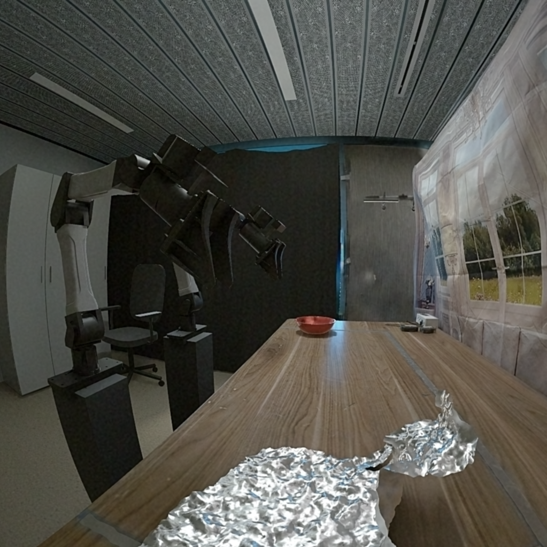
distance the point at (237,449) to the red bowl at pixel (316,325): 70.2 cm
z offset the red bowl at pixel (316,325) from the silver aluminum foil at pixel (299,499): 77.5 cm
the point at (545,369) depth (from camera): 36.6 cm
the point at (415,260) camera range: 138.4 cm
which farther the point at (254,513) or the point at (349,334): The point at (349,334)
